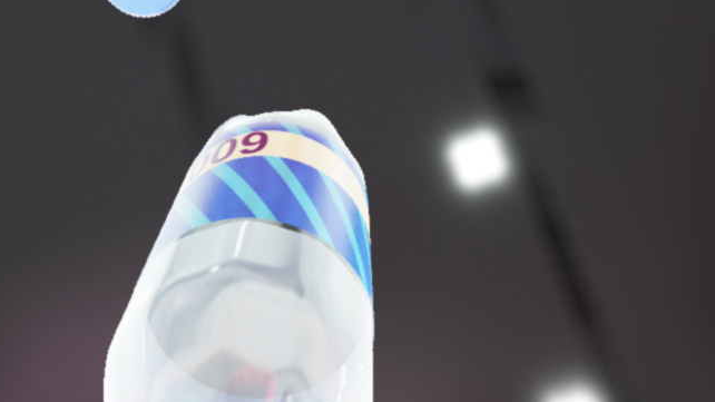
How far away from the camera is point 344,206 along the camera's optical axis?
267 millimetres

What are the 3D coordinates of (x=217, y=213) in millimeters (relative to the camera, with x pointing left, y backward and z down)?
(35, -236, 3)

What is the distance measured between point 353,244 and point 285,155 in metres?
0.041

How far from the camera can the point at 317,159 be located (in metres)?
0.284

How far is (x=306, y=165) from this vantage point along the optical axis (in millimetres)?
275

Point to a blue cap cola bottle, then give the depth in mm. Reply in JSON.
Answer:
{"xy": [251, 245], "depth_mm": 217}

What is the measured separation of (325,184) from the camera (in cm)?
26.9

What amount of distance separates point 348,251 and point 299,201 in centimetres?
1.9

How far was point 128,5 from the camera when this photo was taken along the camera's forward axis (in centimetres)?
31.7

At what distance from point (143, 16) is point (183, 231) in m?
0.115

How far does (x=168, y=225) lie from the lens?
25.2 centimetres

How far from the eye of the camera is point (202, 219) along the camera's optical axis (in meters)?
0.236

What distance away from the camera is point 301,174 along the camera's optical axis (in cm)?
26.6

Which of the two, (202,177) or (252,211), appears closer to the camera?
(252,211)

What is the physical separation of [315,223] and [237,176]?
32mm

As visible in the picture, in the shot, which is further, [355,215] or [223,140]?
[223,140]

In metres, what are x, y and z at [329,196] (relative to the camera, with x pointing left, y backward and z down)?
(0.008, -0.263, -0.001)

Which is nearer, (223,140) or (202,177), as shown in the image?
(202,177)
